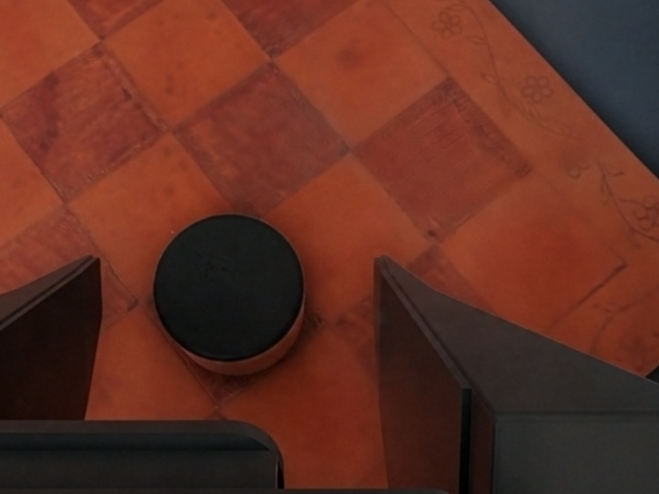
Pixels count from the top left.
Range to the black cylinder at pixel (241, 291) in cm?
16.2 cm.
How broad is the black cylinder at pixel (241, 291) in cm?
2.9 cm.
